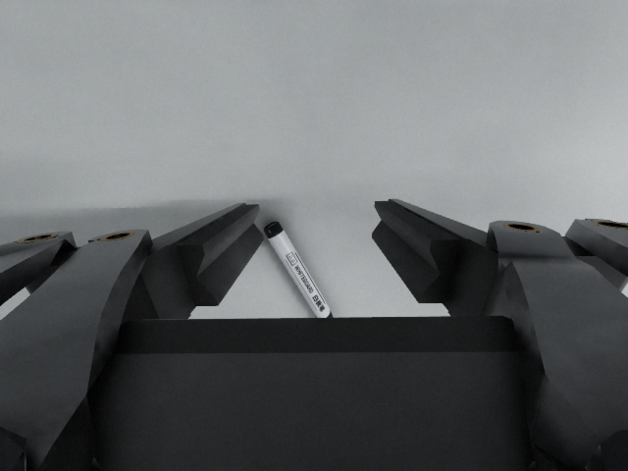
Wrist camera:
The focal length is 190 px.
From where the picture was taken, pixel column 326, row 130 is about 15 centimetres away.
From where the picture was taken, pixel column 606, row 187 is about 23 centimetres away.
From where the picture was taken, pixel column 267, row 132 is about 15 centimetres away.
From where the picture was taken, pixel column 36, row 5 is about 11 centimetres away.
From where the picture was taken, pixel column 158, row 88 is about 13 centimetres away.
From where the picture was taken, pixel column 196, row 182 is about 15 centimetres away.
